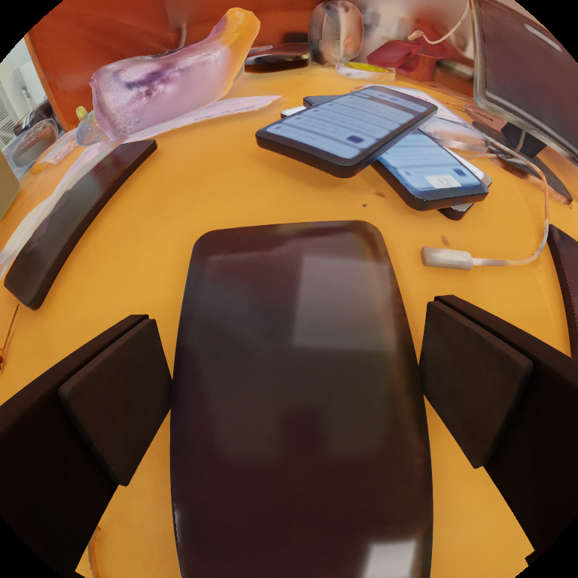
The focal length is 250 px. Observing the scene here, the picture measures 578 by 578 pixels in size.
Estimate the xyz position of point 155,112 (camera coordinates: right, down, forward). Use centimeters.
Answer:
(-13.4, -17.7, 18.4)

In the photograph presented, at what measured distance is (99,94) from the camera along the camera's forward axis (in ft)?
0.502

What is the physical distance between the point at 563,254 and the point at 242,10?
0.364m

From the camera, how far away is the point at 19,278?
0.349ft

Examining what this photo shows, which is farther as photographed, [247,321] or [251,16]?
[251,16]

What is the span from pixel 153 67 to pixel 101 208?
0.483 feet

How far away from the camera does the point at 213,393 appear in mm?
65

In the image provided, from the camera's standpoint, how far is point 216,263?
0.088 m

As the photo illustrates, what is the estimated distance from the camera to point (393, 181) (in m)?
0.115

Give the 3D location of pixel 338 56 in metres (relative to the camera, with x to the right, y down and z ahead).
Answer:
(0.091, -0.430, 0.321)

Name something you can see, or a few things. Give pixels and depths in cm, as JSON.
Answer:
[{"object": "pink plastic bag", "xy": [187, 80], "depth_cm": 16.7}, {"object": "lit phone", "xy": [320, 141], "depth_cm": 11.7}, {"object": "dark phone", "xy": [329, 445], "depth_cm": 5.7}]

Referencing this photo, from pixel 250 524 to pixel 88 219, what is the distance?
0.614ft

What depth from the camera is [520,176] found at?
0.497 feet

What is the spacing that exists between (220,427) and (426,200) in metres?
0.125

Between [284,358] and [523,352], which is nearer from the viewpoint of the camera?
[523,352]

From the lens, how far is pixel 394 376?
0.213 feet

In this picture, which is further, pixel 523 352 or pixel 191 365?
pixel 191 365

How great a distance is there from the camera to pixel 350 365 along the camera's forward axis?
0.068 m
